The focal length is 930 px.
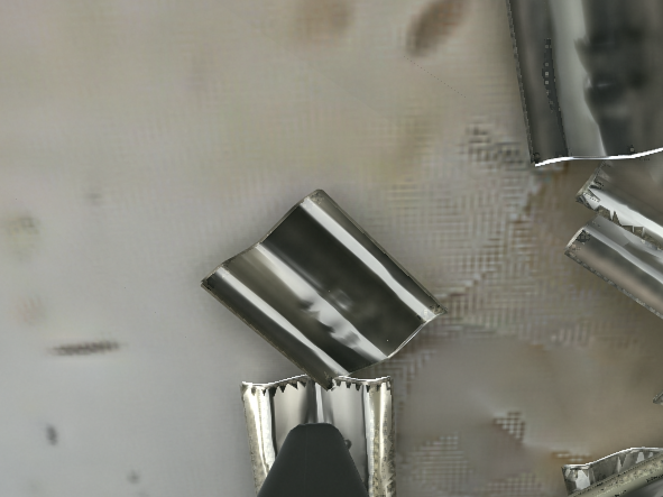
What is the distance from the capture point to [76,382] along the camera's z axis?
94mm

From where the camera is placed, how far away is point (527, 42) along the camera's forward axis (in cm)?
7.2

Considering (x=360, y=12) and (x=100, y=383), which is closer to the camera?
(x=360, y=12)

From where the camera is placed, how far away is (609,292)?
0.09m

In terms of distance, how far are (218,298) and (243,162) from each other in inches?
0.54

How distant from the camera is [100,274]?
87 millimetres

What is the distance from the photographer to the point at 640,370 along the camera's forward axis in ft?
0.31

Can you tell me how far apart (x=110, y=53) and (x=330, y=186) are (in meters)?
0.02

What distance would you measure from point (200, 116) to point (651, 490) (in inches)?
2.29

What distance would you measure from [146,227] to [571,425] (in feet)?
0.16

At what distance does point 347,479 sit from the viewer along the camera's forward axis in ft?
0.27

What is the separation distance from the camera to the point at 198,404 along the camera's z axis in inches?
3.78

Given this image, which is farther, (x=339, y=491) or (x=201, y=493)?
(x=201, y=493)

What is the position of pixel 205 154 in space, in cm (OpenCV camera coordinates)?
(-1.1, -0.8, 8.0)

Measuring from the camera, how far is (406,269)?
0.09 metres

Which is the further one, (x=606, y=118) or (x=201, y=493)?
(x=201, y=493)

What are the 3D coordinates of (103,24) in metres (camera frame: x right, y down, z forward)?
(-0.018, -0.018, 0.074)

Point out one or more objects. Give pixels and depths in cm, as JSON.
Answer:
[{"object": "silver clip", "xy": [362, 300], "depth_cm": 8.6}]
